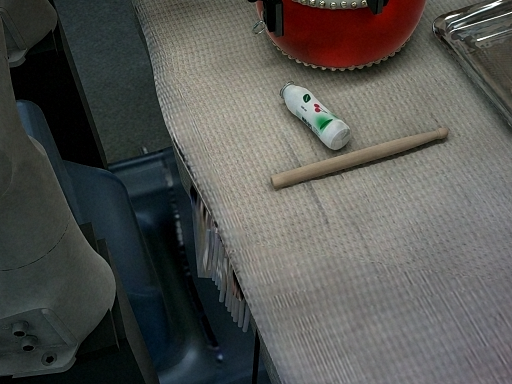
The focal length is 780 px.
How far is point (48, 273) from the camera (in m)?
0.759
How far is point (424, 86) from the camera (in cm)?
105.6
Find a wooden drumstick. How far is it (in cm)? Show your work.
Position in the image: (404, 143)
Edge pixels: (271, 182), (448, 131)
Apparent size = √((448 - 271)² + (182 - 131)²) = 184 px
Actual size ≈ 23.5 cm
Distance from the camera = focal length × actual size / apparent size = 780 × 23.5 / 184 = 99.6 cm
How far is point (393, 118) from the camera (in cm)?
102.3
